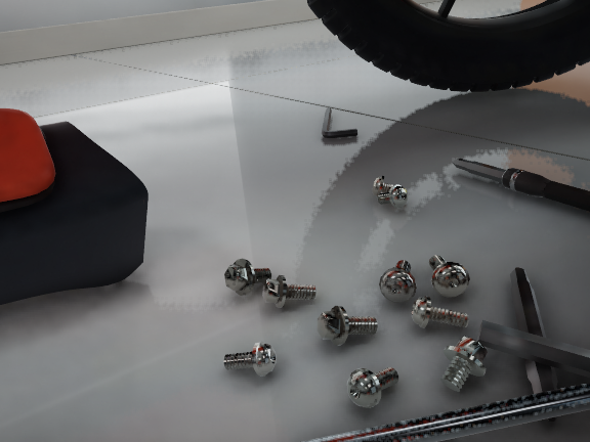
The silver screw at (x=271, y=290) has a depth from the camera of 18.1 centimetres.
The spot at (x=276, y=340) is at a depth of 17.0 centimetres.
From the lens, the black side cover at (x=9, y=192) is about 16.0 centimetres away.
Of the spot at (x=551, y=430) and the spot at (x=451, y=205), the one with the larger depth is the spot at (x=451, y=205).
